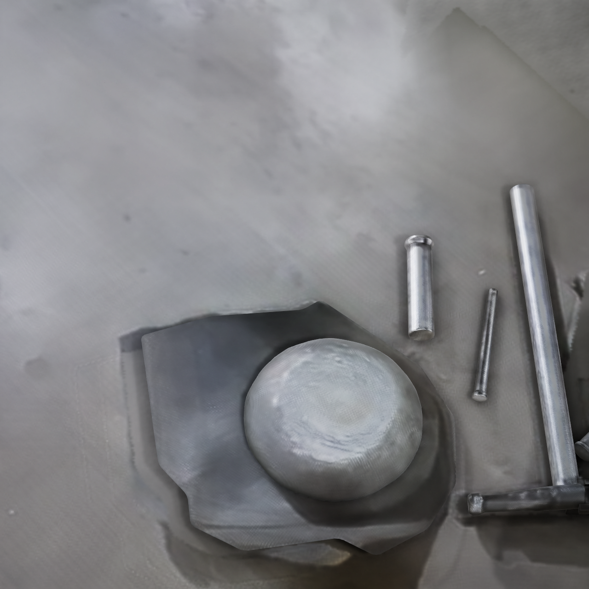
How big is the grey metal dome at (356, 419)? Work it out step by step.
True span ≈ 16.7 cm
Opposite edges: (243, 419), (422, 419)
Span in the image = 422 - 243 = 179 px
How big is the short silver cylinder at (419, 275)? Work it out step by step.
True span ≈ 11.2 cm
Opposite edges: (419, 234), (419, 340)
Span in the image = 340 - 234 = 106 px
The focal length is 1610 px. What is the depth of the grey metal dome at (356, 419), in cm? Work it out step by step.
Depth = focal length × true span / span in the image = 1610 × 16.7 / 179 = 150.2 cm
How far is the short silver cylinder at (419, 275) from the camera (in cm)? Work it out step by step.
Depth = focal length × true span / span in the image = 1610 × 11.2 / 106 = 170.1 cm
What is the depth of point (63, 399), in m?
1.561
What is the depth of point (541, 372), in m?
1.559
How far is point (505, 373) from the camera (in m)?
1.584
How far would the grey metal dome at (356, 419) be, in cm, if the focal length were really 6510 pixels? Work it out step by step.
Depth = focal length × true span / span in the image = 6510 × 16.7 / 179 = 607.4 cm
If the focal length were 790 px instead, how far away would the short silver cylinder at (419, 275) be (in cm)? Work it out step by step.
Depth = focal length × true span / span in the image = 790 × 11.2 / 106 = 83.5 cm
